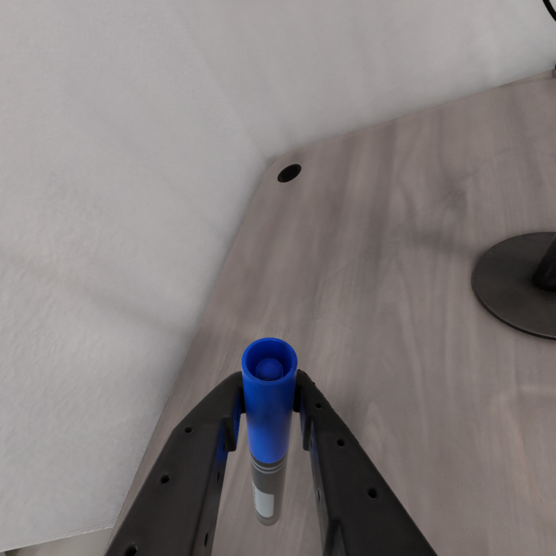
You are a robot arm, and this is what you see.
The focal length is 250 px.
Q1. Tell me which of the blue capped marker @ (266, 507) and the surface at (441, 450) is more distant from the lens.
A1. The more distant is the surface at (441, 450).

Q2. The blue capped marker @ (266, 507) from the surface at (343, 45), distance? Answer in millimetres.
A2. My estimate is 603 mm.

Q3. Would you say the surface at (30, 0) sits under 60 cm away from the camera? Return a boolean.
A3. true

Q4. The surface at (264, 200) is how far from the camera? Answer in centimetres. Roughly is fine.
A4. Roughly 57 cm from the viewpoint.

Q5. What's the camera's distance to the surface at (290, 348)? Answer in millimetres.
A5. Close to 63 mm.

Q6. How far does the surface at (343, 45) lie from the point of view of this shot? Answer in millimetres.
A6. The surface at (343, 45) sits about 431 mm away.

